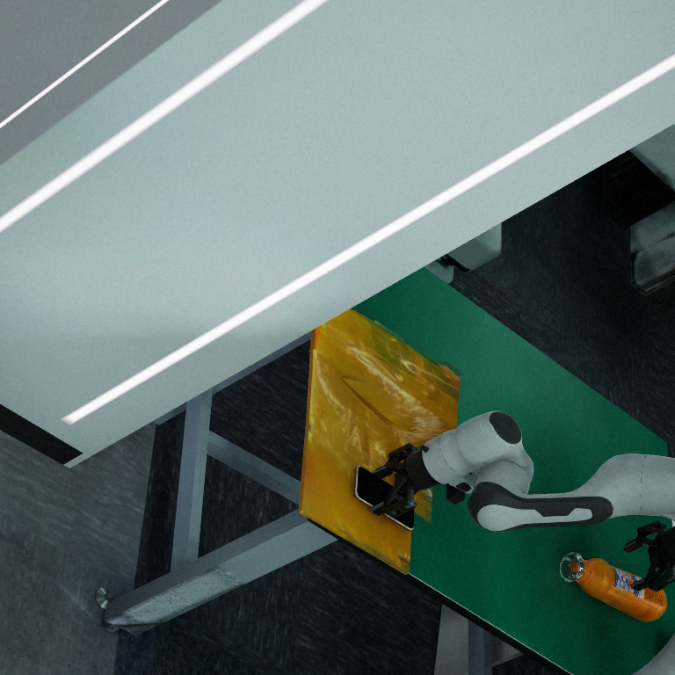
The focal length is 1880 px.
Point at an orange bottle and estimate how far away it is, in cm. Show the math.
Location: (640, 602)
Edge pixels: (613, 607), (630, 573)
Apparent size = sqrt((630 - 613)^2 + (607 - 573)^2) = 38 px
Physical size: about 8.4 cm
Distance = focal length * physical size / apparent size = 1880 * 8.4 / 38 = 415.6 cm
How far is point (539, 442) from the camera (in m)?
4.179
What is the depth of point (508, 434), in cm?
342.5
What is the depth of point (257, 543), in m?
3.743
